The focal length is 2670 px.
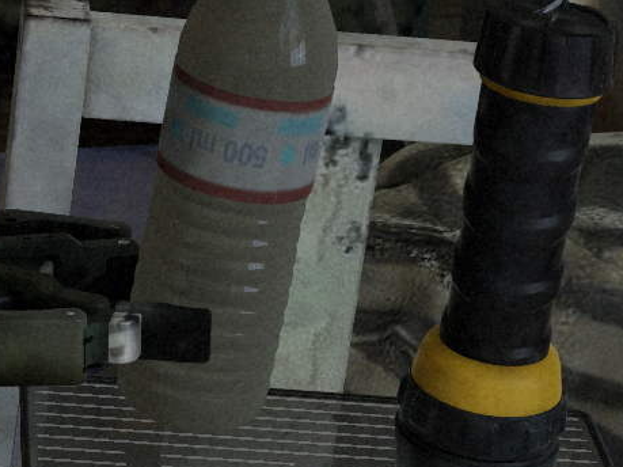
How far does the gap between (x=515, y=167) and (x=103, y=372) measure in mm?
739

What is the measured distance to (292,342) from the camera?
127.8 cm

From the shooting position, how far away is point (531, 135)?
1009 mm

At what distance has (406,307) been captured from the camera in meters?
1.495

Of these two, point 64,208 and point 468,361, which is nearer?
point 468,361

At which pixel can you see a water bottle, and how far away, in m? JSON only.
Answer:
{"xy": [253, 186], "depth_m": 0.999}

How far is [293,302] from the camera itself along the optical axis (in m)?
1.270

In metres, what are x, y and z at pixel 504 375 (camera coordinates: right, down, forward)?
(0.075, 0.055, 1.044)

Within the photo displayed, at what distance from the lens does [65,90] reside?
1200 mm

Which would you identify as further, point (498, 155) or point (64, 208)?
point (64, 208)

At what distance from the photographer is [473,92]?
4.056 feet

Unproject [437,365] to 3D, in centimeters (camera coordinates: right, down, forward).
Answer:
(5.0, 5.2, 105.2)

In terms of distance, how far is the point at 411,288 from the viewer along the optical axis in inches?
59.06

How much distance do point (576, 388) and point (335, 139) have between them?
0.881 ft

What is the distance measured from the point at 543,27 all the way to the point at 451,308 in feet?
0.406

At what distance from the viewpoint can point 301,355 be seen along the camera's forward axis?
1.281 m

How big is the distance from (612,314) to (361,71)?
0.905 feet

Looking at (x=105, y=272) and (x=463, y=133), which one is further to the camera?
(x=463, y=133)
